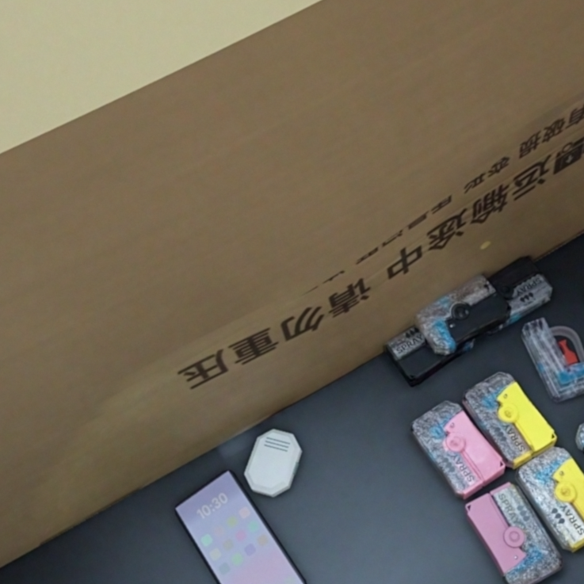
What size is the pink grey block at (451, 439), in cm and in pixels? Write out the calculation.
True size ~ 9.2 cm
Opposite edges: (430, 410), (484, 485)
Apparent size = sqrt((484 - 430)**2 + (485 - 410)**2) = 92 px
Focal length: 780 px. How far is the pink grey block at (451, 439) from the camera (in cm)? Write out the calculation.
Depth = focal length * true size / apparent size = 780 * 9.2 / 92 = 78.0 cm
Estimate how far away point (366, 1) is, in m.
0.454
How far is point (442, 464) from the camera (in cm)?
77.5
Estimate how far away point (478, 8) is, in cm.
51.3
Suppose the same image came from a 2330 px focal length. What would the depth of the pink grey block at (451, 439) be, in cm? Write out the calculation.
Depth = focal length * true size / apparent size = 2330 * 9.2 / 92 = 233.0 cm
